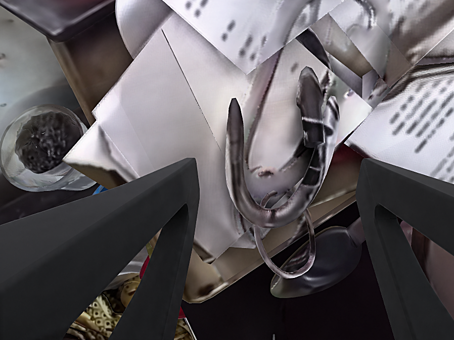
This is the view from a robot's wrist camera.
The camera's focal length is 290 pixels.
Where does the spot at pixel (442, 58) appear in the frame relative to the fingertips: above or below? above
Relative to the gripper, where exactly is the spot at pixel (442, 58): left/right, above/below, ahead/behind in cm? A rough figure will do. 6 centimetres right, 3 centimetres up and 3 centimetres forward
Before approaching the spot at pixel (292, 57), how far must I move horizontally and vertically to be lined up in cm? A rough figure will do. 1 centimetre right and 3 centimetres up
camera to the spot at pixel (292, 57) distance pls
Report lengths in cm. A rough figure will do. 10 centimetres
